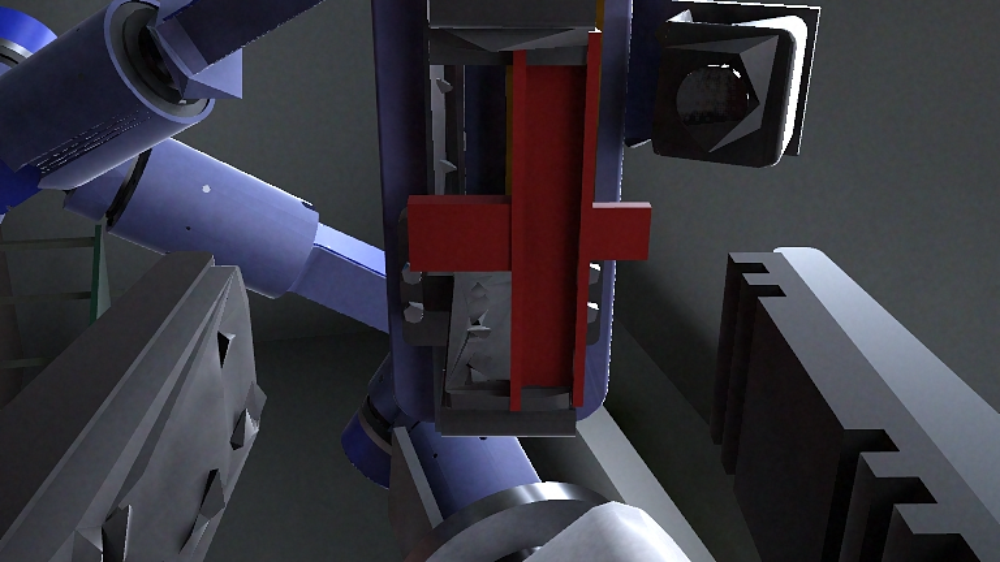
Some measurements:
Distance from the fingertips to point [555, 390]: 3.3 centimetres.
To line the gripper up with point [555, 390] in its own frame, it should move 0.7 centimetres right and 2.0 centimetres down.
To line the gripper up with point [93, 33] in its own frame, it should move 17.7 centimetres left and 2.6 centimetres down.
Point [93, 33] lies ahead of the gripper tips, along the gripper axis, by 34.5 centimetres.
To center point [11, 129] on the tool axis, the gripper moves 22.8 centimetres left and 7.2 centimetres down.
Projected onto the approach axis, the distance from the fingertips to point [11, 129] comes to 35.4 centimetres.
